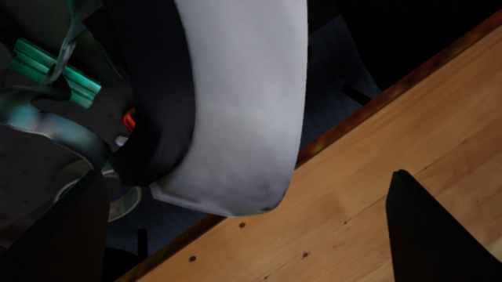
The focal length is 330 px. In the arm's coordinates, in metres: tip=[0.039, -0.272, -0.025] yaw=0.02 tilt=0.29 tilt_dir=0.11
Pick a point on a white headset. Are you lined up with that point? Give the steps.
White headset: at (236, 87)
Going straight down, the gripper lands at: (206, 102)
Gap right in the image: about 0.011 m
Gap up in the image: about 0.009 m
Image right, in the arm's axes = (cos(yaw), sin(yaw)) = (cos(0.02), sin(0.02)) = (1.000, 0.020)
Image up, in the arm's axes = (-sin(yaw), cos(yaw)) = (-0.020, 1.000)
Move = gap right * image right + gap up * image up = 0.011 * (1.000, 0.020) + 0.009 * (-0.020, 1.000) = (0.011, 0.009) m
New position = tip + move = (0.039, -0.272) + (0.011, 0.009) = (0.050, -0.263) m
Distance to move = sqrt(0.011^2 + 0.009^2) = 0.014 m
Lined up (within 0.02 m)? 0.014 < 0.02, so yes
